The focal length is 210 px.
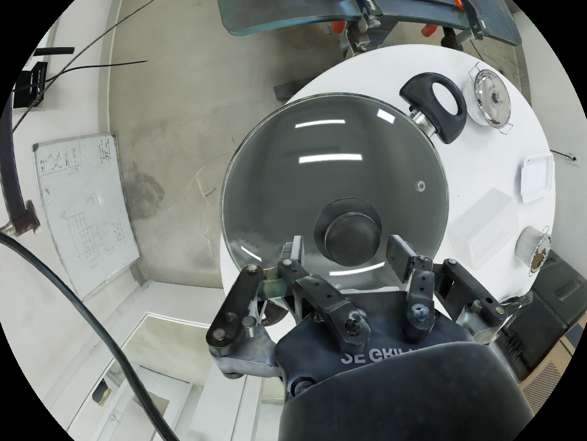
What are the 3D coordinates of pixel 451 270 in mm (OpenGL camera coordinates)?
(91, -29, -98)

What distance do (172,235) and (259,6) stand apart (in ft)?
4.208

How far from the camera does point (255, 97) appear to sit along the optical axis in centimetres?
89.6

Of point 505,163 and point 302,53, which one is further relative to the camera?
point 302,53

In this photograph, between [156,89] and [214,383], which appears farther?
[156,89]

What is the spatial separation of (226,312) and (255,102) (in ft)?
3.383

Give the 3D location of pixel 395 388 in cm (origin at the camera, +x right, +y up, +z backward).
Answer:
(1.9, -3.2, -2.8)

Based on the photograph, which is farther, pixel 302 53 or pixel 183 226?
pixel 183 226

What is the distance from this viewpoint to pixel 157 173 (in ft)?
3.457

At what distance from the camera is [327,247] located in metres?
0.162

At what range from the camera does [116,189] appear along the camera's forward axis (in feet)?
3.395

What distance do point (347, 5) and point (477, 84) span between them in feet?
0.731

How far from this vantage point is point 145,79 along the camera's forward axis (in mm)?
852

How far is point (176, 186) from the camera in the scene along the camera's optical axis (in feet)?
3.530

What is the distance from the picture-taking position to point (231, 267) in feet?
1.199

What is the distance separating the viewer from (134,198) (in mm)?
1118

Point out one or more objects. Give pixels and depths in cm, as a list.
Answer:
- large black pot [423, 95]: 15.7 cm
- small low steel pot [477, 114]: 22.0 cm
- translucent cover [468, 244]: 25.6 cm
- whiteboard [87, 217]: 82.6 cm
- small tall steel pot [525, 254]: 27.5 cm
- white flat tray [532, 190]: 26.0 cm

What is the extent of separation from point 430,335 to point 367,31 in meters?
0.563
